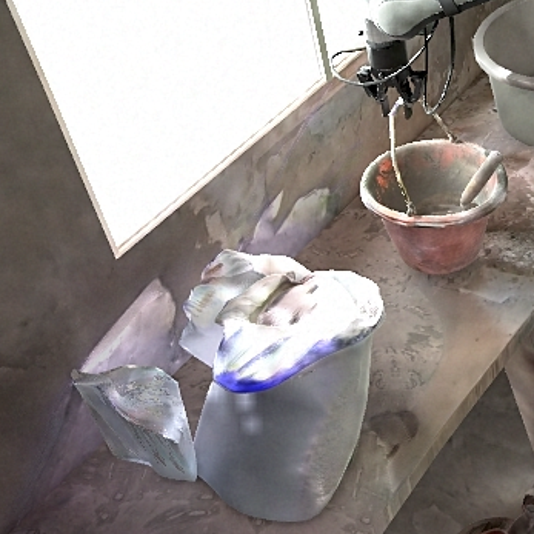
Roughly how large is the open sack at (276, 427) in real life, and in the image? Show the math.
Actual size ≈ 46.4 cm
Edges: (257, 517), (309, 274)
Size in pixels = √((309 − 257)² + (517 − 274)²) = 249 px
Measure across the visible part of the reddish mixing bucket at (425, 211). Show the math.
Actual size ≈ 28.8 cm
Edges: (400, 256), (456, 135)
Size in pixels = √((456 − 400)² + (256 − 135)²) = 133 px
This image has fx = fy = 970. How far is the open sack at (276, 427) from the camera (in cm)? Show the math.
Depth = focal length × actual size / size in pixels = 970 × 46.4 / 249 = 180.8 cm
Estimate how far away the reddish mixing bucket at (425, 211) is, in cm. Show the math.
Depth = focal length × actual size / size in pixels = 970 × 28.8 / 133 = 210.0 cm
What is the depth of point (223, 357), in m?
1.66
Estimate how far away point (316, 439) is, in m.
1.65
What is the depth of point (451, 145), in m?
2.08
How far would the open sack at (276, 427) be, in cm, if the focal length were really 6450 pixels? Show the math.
Depth = focal length × actual size / size in pixels = 6450 × 46.4 / 249 = 1201.9 cm
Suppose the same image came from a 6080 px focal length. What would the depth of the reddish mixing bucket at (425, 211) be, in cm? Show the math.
Depth = focal length × actual size / size in pixels = 6080 × 28.8 / 133 = 1316.6 cm
